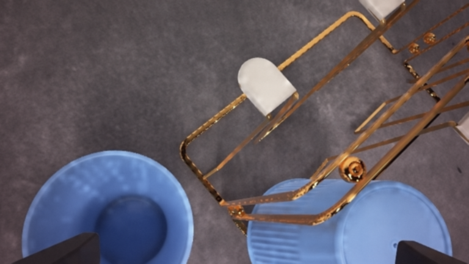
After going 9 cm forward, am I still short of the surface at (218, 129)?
Yes
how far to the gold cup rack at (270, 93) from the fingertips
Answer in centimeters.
Right now, the gold cup rack at (270, 93) is 8.8 cm from the gripper tips.
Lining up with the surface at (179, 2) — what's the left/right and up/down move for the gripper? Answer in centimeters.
The gripper is lined up with the surface at (179, 2) once it moves 5.4 cm to the left and 10.5 cm up.
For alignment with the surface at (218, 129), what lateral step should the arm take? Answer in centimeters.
The off-center distance of the surface at (218, 129) from the gripper centerline is 1.6 cm to the left.
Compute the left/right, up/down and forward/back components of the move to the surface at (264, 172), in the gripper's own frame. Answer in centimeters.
The hand-frame displacement from the fingertips to the surface at (264, 172) is 2.3 cm to the right, 4.3 cm down and 20.5 cm forward.
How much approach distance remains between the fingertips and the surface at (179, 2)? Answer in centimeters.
The axial distance from the jaws to the surface at (179, 2) is 26.6 cm.
